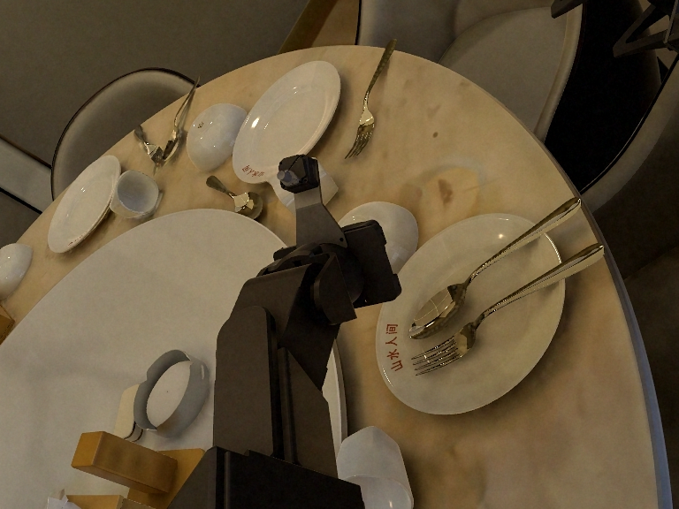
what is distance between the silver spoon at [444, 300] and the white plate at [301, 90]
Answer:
505 millimetres.
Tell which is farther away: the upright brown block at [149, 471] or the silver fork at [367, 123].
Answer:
The silver fork.
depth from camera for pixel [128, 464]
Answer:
860 millimetres.
